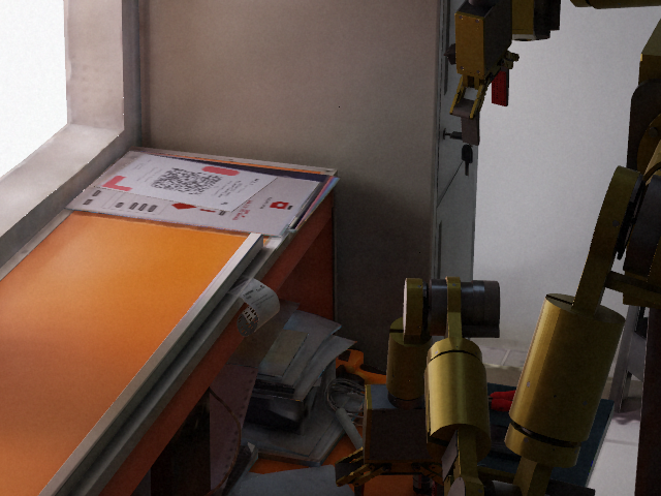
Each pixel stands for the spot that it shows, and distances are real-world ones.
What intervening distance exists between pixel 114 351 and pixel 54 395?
0.125m

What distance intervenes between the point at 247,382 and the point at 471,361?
64.2 centimetres

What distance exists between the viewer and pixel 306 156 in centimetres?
295.5

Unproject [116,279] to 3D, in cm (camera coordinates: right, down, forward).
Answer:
(-26.4, 3.9, 255.5)

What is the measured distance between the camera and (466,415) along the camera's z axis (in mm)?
2126

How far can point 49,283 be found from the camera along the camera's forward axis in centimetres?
253.9

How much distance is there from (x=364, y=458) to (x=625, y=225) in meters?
0.581

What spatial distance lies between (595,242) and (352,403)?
0.984 meters

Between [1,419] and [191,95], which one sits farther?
[191,95]

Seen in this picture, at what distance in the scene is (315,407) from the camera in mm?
2849

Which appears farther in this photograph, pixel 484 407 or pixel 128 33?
pixel 128 33

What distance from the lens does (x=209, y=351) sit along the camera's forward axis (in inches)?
95.43

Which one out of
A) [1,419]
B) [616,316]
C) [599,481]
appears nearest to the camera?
[616,316]

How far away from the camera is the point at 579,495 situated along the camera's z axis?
6.816 feet

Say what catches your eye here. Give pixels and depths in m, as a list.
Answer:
- papers (328,185): 2.870 m
- notice (207,178): 2.869 m
- leaflet (281,200): 2.800 m
- long grey rail (192,317): 2.414 m

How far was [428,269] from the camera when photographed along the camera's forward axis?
2.974 meters

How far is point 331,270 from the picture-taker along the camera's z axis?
2.971 m

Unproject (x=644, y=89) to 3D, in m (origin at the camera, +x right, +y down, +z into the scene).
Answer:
(0.330, -0.166, 2.179)
